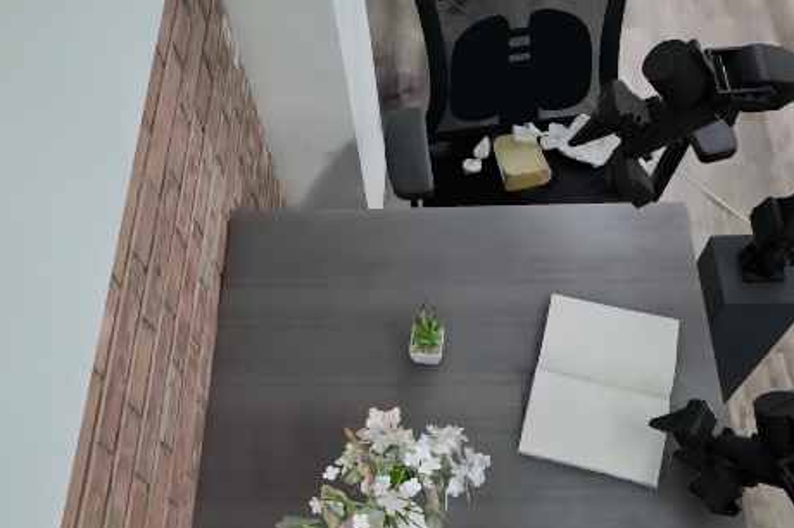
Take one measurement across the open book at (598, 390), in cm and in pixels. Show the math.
Physical size ≈ 21.5 cm
Endpoints: (533, 377), (669, 404)
Size in pixels = sqrt((669 - 533)^2 + (404 - 377)^2) = 139 px
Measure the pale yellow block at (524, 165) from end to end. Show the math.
Physical size ≈ 13.0 cm
Endpoints: (515, 134), (530, 186)
Size in pixels = sqrt((530 - 515)^2 + (186 - 134)^2) = 54 px
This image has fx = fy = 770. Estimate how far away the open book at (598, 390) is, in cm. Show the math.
Depth = focal length * physical size / size in pixels = 770 * 21.5 / 139 = 119.1 cm
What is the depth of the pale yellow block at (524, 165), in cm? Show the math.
Depth = focal length * physical size / size in pixels = 770 * 13.0 / 54 = 185.4 cm
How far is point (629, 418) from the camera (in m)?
1.19
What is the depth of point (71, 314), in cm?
50.9
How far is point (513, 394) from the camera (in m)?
1.24
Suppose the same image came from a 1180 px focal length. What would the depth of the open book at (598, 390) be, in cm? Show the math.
Depth = focal length * physical size / size in pixels = 1180 * 21.5 / 139 = 182.5 cm
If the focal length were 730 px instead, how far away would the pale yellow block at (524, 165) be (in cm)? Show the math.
Depth = focal length * physical size / size in pixels = 730 * 13.0 / 54 = 175.7 cm
